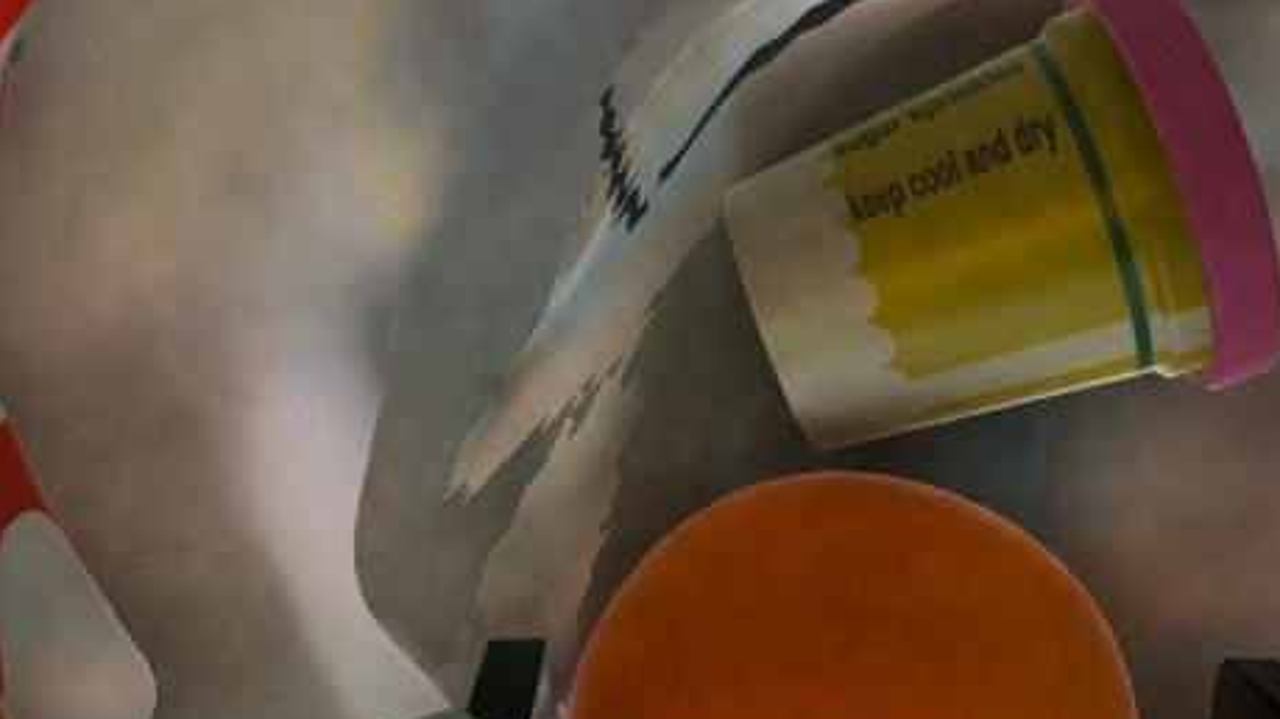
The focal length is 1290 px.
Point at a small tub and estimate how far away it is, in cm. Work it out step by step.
Position in the image: (896, 238)
Opposite edges: (914, 97), (1016, 403)
Size in the image = sqrt((1016 - 914)^2 + (403 - 97)^2) = 323 px
Physical size: about 3.9 cm
Depth = focal length * physical size / size in the image = 1290 * 3.9 / 323 = 15.6 cm
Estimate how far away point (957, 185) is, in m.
0.14
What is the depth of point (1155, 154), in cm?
13.7
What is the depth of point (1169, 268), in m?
0.14
